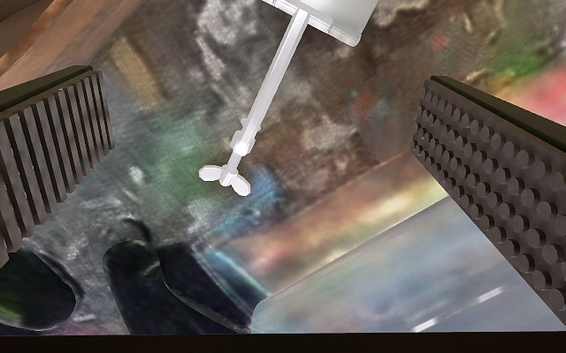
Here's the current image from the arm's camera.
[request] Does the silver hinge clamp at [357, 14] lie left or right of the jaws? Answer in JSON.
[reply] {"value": "right"}
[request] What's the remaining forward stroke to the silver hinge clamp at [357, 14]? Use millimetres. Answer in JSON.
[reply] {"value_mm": 61}
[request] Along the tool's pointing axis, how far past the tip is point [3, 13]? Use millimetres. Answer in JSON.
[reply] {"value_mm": 69}
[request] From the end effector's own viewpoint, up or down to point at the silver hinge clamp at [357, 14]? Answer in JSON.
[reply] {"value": "up"}
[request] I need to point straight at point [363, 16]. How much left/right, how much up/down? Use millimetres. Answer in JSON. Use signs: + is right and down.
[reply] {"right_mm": 44, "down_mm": -21}
